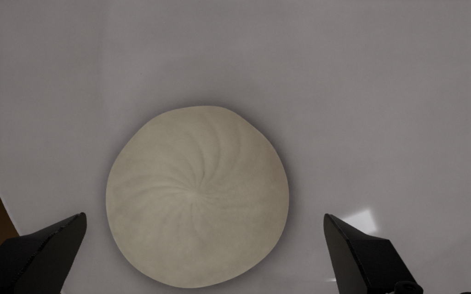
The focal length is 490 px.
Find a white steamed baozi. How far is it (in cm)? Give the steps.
Location: (181, 228)
Opposite edges: (109, 225), (283, 167)
Apparent size = √((283 − 109)² + (225 − 167)²) = 183 px
True size ≈ 7.3 cm
Depth = focal length × true size / apparent size = 490 × 7.3 / 183 = 19.5 cm
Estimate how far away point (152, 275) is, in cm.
19.5
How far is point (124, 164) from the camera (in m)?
0.194
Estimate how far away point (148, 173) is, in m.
0.182
